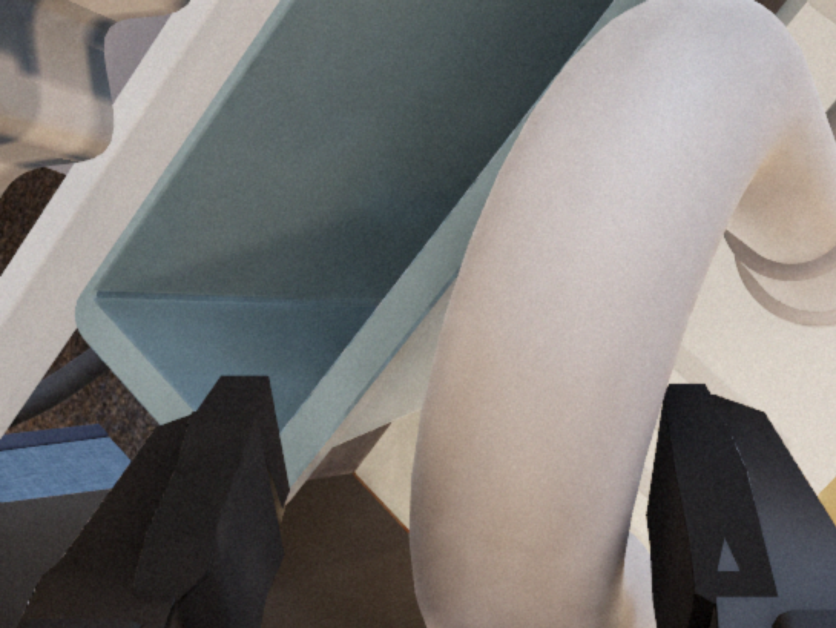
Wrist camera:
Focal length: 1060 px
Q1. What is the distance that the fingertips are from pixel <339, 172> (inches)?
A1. 4.2

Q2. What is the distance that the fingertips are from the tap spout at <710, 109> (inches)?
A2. 2.0

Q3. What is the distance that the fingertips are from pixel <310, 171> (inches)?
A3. 4.0

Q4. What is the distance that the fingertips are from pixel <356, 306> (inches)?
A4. 5.6

